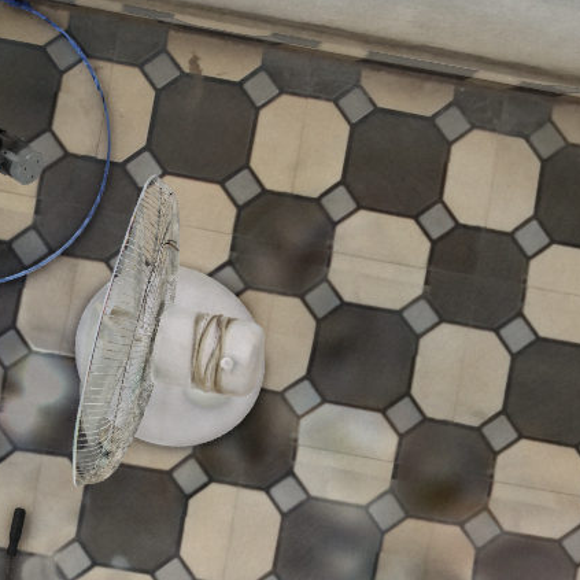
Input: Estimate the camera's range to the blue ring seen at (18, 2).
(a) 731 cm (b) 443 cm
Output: (b) 443 cm
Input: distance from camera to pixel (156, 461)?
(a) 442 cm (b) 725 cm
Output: (a) 442 cm
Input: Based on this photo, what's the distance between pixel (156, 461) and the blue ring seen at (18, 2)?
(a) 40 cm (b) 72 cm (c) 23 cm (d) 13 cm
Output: (b) 72 cm
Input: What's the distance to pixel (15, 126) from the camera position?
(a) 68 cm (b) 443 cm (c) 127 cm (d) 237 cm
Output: (b) 443 cm
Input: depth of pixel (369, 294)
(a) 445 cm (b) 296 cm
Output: (a) 445 cm
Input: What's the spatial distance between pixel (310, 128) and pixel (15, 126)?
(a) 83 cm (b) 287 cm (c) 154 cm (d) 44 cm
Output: (d) 44 cm
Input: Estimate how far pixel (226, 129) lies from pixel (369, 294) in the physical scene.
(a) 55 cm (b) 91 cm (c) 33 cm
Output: (c) 33 cm
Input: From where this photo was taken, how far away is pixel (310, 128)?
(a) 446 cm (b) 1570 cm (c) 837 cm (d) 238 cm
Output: (a) 446 cm
